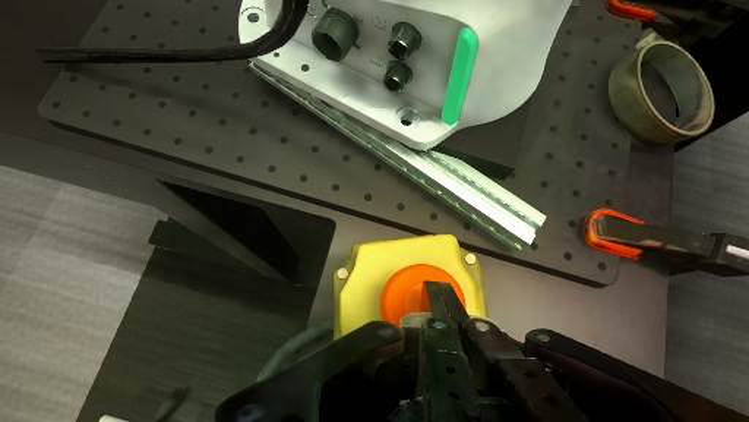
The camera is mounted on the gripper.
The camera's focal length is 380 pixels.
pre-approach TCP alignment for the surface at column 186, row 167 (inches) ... left 6.8; up 1.8
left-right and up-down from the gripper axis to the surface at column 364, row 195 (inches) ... left 1.3; up 1.1
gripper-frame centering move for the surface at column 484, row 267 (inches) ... right 2.2; down 1.0
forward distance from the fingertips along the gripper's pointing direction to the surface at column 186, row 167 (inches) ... 5.5
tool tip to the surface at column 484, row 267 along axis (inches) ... 4.3
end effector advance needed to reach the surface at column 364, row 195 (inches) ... 4.8
